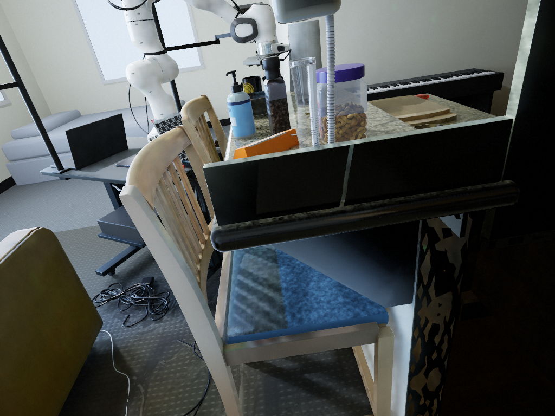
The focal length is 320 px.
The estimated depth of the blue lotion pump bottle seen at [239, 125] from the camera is 92.5 centimetres.
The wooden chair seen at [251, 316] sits 79.3 centimetres from the camera.
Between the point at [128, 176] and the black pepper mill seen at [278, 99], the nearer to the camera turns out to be the point at [128, 176].
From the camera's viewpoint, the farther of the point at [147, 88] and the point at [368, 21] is the point at [368, 21].
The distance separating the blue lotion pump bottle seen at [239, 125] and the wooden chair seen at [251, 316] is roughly 52.1 centimetres.
